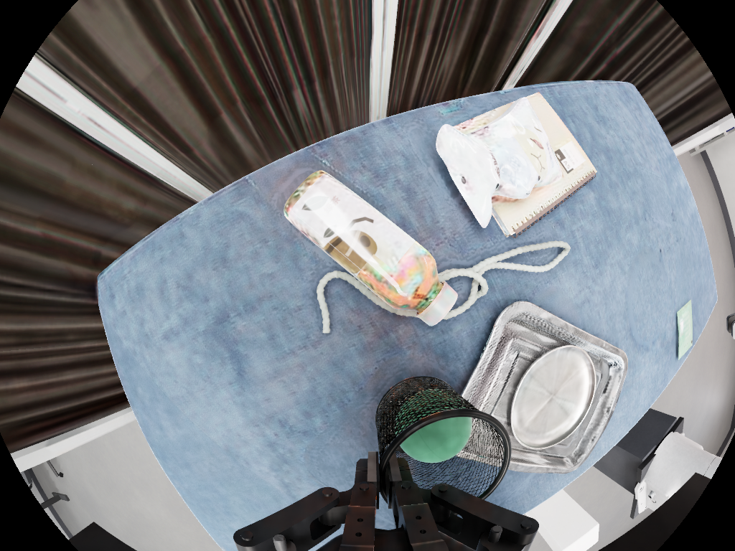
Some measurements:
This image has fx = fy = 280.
Point (281,400) lies at roughly 273 mm from the camera.
Going straight from the braided cord at (459,310) to the white snack bag at (472,158) covers 154 mm.
In this image, the depth of the black mesh pen cup at (389,424) is roughly 170 mm.
The range from the camera to the braided cord at (459,310) is 273 mm.
The drink bottle at (410,288) lies at roughly 224 mm from the camera.
The distance from the camera to the round dish at (536,399) is 267 mm.
